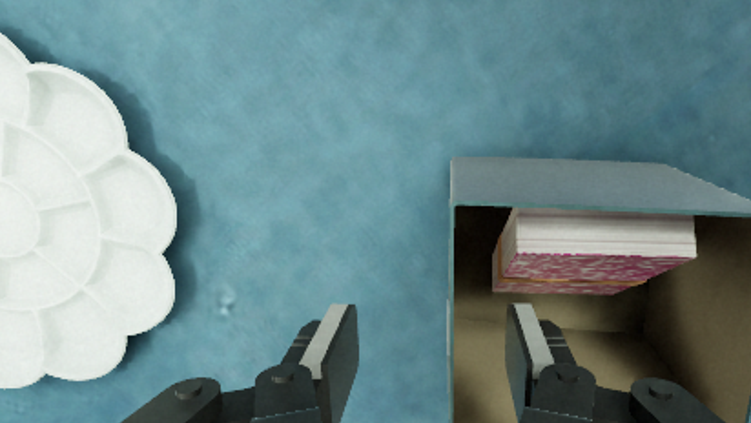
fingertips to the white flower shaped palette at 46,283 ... 9.0 in
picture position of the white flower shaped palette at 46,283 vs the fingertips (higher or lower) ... higher
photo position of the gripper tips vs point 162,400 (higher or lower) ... higher
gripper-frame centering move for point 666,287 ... right by 4.2 in, then down by 0.8 in
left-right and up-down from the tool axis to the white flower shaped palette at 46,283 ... left by 7.8 in, then down by 1.0 in
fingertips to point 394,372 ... 5.4 in
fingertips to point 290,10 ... 6.4 in
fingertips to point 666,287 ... 5.5 in
